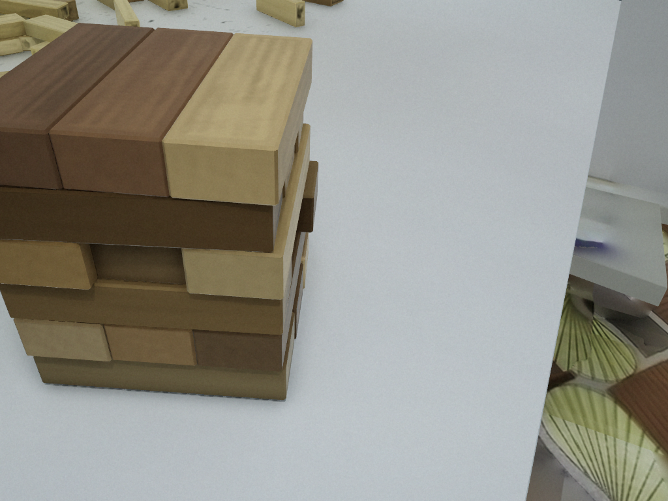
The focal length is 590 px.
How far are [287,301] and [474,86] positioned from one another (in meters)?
0.249

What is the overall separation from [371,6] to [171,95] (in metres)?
0.399

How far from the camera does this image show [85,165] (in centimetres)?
11.5

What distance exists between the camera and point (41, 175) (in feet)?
0.383

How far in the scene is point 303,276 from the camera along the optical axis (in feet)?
0.622

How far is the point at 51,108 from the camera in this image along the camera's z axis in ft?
0.391

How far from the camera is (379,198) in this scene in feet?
0.805

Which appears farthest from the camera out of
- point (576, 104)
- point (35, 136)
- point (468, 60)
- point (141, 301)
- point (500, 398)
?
point (468, 60)

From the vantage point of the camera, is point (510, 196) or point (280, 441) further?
point (510, 196)

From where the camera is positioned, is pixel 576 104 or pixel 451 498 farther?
pixel 576 104

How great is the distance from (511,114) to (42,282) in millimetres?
261

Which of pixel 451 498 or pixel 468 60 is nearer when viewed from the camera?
pixel 451 498

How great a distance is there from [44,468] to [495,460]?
110 mm

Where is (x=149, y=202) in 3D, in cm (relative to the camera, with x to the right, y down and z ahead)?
(-3.7, -1.0, 11.9)

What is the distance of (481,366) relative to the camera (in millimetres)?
173

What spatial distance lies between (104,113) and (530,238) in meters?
0.165

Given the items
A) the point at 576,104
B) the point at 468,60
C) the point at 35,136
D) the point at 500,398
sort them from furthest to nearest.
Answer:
1. the point at 468,60
2. the point at 576,104
3. the point at 500,398
4. the point at 35,136

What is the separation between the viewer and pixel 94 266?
13.5 centimetres

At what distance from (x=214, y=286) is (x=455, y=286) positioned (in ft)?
0.320

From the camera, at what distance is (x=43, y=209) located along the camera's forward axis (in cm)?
12.1

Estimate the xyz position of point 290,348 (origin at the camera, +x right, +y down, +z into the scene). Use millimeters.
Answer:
(-12, 27, 163)

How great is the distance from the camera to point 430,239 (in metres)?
0.223

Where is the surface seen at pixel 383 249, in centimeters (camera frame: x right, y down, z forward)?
(1.8, 0.0, 21.7)
